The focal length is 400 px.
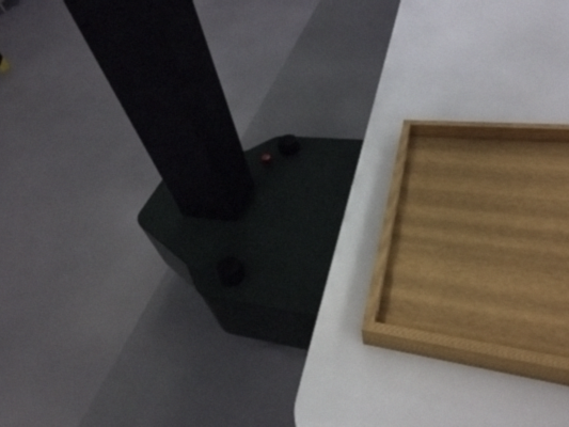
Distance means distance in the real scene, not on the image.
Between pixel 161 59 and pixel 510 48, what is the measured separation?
1.923ft

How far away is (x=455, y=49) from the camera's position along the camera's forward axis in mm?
582

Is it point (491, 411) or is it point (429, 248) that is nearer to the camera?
point (491, 411)

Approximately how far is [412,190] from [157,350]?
1.06m

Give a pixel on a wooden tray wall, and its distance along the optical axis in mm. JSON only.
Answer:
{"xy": [537, 133], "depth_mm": 410}

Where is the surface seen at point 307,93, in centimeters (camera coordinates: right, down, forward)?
(12.0, -60.8, 205.0)

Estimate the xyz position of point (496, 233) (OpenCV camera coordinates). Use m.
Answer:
(0.187, 0.017, 0.352)

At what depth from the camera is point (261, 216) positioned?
1091mm

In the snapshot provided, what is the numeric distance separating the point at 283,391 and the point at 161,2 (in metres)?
0.94

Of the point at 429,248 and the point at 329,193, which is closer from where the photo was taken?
the point at 429,248

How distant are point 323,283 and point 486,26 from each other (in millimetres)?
579

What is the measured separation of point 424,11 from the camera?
682 mm

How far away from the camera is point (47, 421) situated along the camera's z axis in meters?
1.14

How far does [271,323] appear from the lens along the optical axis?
0.96 meters

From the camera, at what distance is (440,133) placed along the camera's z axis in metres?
0.45

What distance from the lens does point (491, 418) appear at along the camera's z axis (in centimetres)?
26.6

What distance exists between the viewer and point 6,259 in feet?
5.30

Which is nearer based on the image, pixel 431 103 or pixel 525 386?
pixel 525 386
